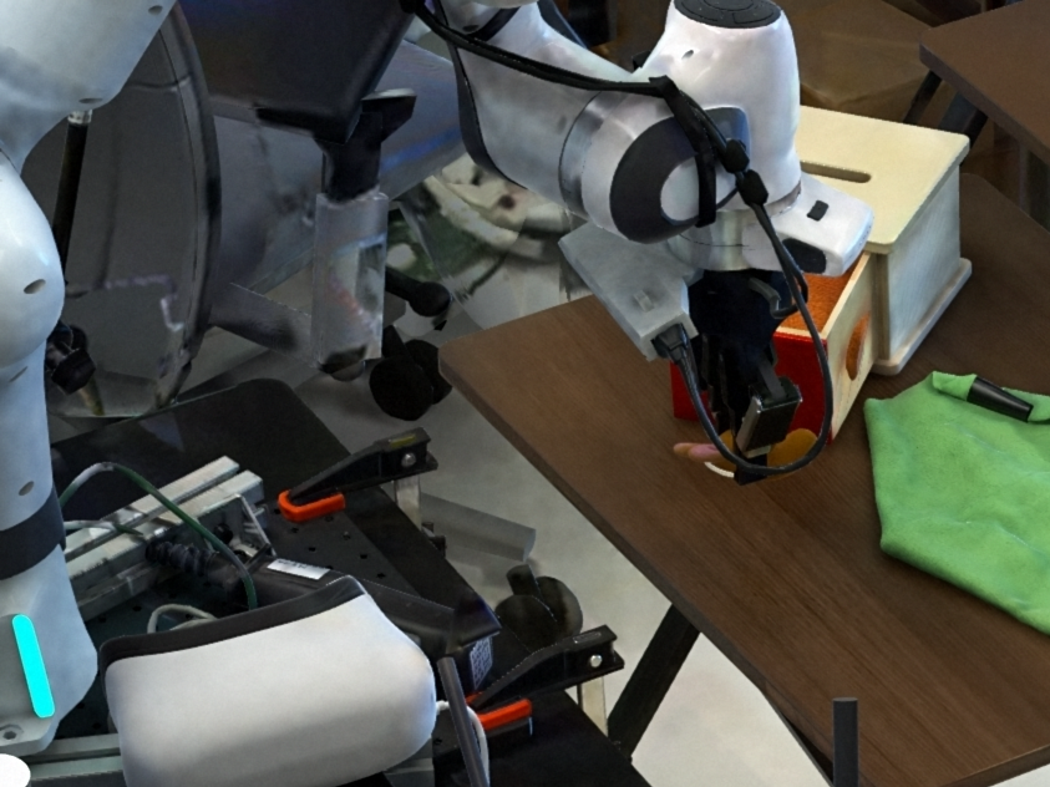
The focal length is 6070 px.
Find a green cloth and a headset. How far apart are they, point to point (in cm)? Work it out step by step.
Green cloth: pixel (989, 527), depth: about 405.9 cm
Headset: pixel (218, 694), depth: about 354.7 cm
Gap across the image: about 47.8 cm
Depth gap = 405.9 - 354.7 = 51.2 cm
Distance = sqrt(gap across the image^2 + depth gap^2) = sqrt(47.8^2 + 51.2^2) = 70.0 cm
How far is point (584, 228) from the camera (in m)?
3.951
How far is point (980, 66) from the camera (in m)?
4.324
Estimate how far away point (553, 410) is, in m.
4.205
